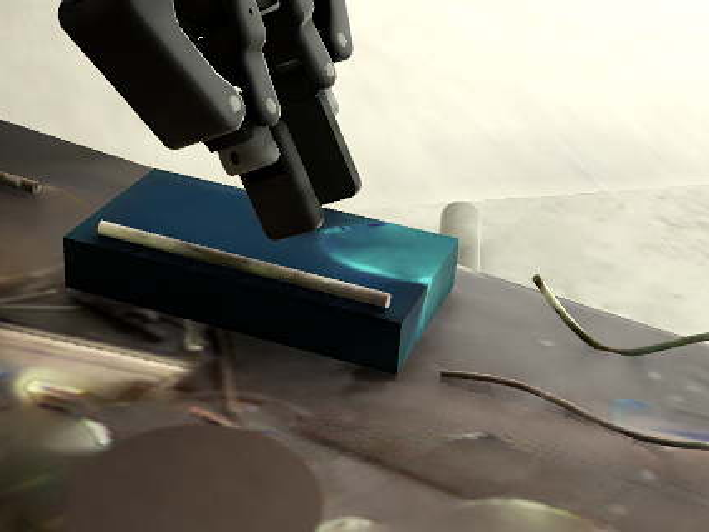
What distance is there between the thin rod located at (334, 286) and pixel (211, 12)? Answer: 11.0 centimeters
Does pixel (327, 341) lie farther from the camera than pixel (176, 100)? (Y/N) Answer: Y
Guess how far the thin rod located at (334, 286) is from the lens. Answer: 44.9 centimeters
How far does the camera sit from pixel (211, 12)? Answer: 39.4 centimeters
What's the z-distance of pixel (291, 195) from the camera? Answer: 41.3 centimeters
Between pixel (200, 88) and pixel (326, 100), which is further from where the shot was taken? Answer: Pixel (326, 100)
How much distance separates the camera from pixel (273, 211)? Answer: 41.9 centimeters
